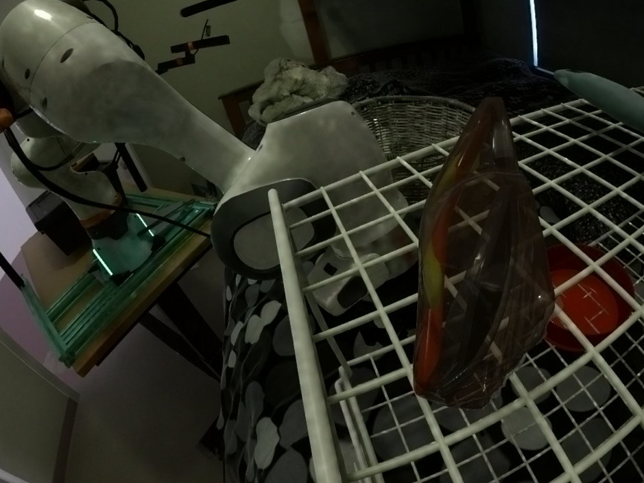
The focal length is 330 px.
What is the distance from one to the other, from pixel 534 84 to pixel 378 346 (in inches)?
53.14

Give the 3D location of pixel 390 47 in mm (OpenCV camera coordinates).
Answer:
(384, -1057, 1571)

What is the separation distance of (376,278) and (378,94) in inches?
44.75

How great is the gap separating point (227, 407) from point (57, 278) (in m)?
0.734

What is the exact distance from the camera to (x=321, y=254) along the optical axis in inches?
25.57

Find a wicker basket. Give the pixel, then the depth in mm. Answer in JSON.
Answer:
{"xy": [471, 108], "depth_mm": 465}

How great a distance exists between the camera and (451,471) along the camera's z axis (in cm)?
6.5

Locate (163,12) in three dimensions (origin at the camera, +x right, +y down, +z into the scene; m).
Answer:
(-0.849, -1.225, 1.332)

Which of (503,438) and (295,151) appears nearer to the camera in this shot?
(295,151)

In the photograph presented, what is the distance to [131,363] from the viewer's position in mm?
1527

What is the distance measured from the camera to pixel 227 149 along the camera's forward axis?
1.158 ft

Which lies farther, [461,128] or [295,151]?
[461,128]

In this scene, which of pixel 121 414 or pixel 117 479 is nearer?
pixel 117 479

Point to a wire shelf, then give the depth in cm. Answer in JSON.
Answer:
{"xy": [306, 357], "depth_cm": 8.7}

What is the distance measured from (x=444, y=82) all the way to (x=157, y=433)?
209.9 cm

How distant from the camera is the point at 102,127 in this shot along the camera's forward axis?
0.789 ft

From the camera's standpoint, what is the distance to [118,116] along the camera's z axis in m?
0.246

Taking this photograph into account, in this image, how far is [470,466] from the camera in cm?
30.1

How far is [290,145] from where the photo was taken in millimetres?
254
